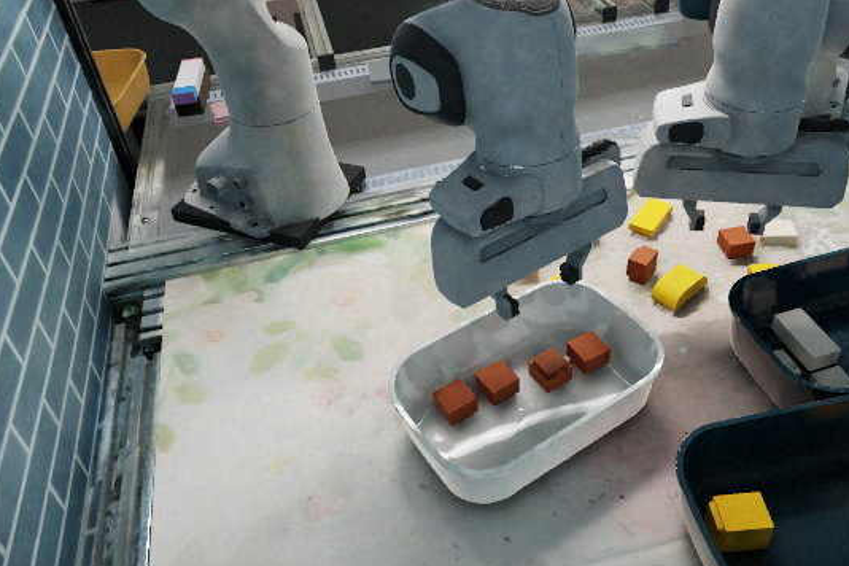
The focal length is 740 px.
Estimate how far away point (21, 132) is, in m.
0.739
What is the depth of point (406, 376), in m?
0.704
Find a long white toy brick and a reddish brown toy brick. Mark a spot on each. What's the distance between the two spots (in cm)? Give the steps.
Long white toy brick: pixel (816, 352), depth ≈ 72.8 cm
Reddish brown toy brick: pixel (590, 350), depth ≈ 74.5 cm
Offset across the image ≈ 21.9 cm
Depth offset = 74.5 - 72.8 = 1.7 cm
Straight-line distance = √(offset across the image² + depth offset²) = √(21.9² + 1.7²) = 22.0 cm
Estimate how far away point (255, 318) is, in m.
0.847
